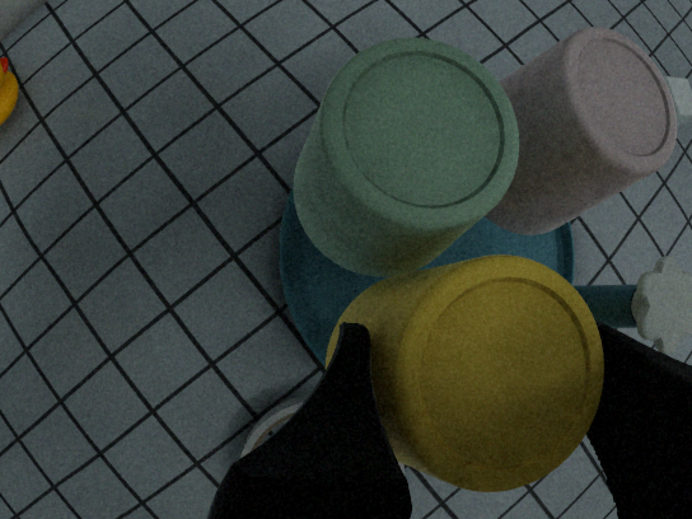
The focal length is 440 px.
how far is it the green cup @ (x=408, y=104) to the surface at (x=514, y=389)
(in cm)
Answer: 7.5 cm
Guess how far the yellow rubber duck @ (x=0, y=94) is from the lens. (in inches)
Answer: 8.3 in
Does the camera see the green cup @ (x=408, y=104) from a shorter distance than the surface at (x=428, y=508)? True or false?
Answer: true
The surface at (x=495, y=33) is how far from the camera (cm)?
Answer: 27.4 cm
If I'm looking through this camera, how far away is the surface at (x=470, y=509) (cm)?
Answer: 24.1 cm
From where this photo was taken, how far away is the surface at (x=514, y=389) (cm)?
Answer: 9.2 cm
